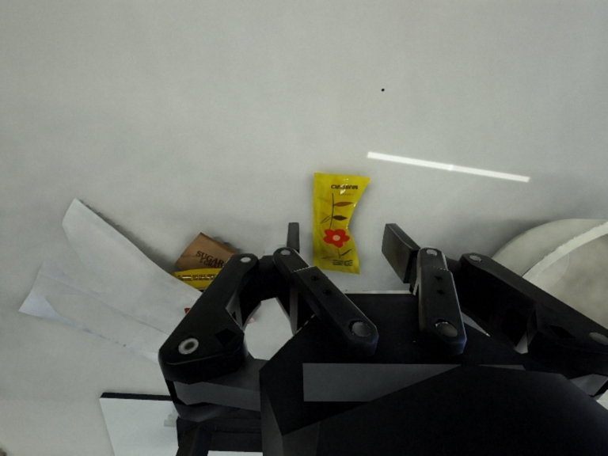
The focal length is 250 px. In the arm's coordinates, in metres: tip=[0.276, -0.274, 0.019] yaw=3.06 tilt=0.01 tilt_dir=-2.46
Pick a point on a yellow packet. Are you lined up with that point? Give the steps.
Yellow packet: at (326, 246)
Going straight down, the gripper lands at: (338, 228)
Error right in the image ~ -0.007 m
Error up in the image ~ -0.018 m
Image right, in the arm's axes = (cos(yaw), sin(yaw)) = (cos(3.06), sin(3.06)) = (-0.997, 0.082)
Image up, in the arm's axes = (-sin(yaw), cos(yaw)) = (-0.082, -0.997)
Move = error right * image right + error up * image up = -0.007 * (-0.997, 0.082) + (-0.018) * (-0.082, -0.997) = (0.008, 0.017) m
Goal = tip + move = (0.276, -0.274) + (0.008, 0.017) = (0.284, -0.257) m
Length of the move = sqrt(0.008**2 + 0.017**2) = 0.019 m
Lined up (within 0.02 m)? 0.019 < 0.02, so yes
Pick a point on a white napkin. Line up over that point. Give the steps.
White napkin: at (147, 296)
Going straight down, the gripper lands at: (338, 228)
Error right in the image ~ -0.148 m
Error up in the image ~ -0.062 m
Image right, in the arm's axes = (cos(yaw), sin(yaw)) = (cos(3.06), sin(3.06)) = (-0.997, 0.082)
Image up, in the arm's axes = (-sin(yaw), cos(yaw)) = (-0.082, -0.997)
Move = error right * image right + error up * image up = -0.148 * (-0.997, 0.082) + (-0.062) * (-0.082, -0.997) = (0.153, 0.050) m
Goal = tip + move = (0.276, -0.274) + (0.153, 0.050) = (0.429, -0.224) m
Length of the move = sqrt(0.153**2 + 0.050**2) = 0.161 m
Already lined up (within 0.02 m)? 0.161 >= 0.02, so no
